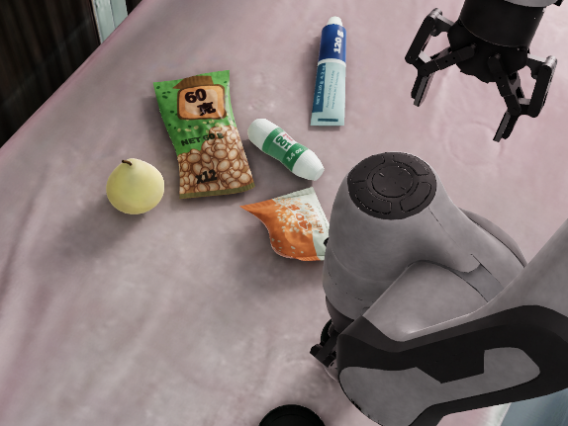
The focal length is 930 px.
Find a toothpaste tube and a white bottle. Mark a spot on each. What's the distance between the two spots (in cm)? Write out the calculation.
Toothpaste tube: at (335, 45), depth ~ 133.0 cm
White bottle: at (272, 146), depth ~ 123.8 cm
Difference in the image plane ~ 17.5 cm
Depth difference = 133.0 - 123.8 = 9.2 cm
Straight-line distance = sqrt(difference in the image plane**2 + depth difference**2) = sqrt(17.5**2 + 9.2**2) = 19.8 cm
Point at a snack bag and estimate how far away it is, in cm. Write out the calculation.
Location: (198, 147)
Opposite edges: (172, 142), (237, 128)
Size in the image = sqrt((237 - 172)**2 + (142 - 128)**2) = 66 px
True size ~ 9.0 cm
Distance from the camera = focal length * true size / size in the image = 930 * 9.0 / 66 = 126.8 cm
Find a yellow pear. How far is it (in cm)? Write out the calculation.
Location: (128, 193)
Opposite edges: (116, 208), (153, 167)
Size in the image = sqrt((153 - 116)**2 + (208 - 167)**2) = 55 px
True size ~ 7.0 cm
Distance from the camera = focal length * true size / size in the image = 930 * 7.0 / 55 = 118.4 cm
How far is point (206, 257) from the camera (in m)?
1.186
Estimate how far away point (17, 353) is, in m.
1.118
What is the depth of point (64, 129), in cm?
128.9
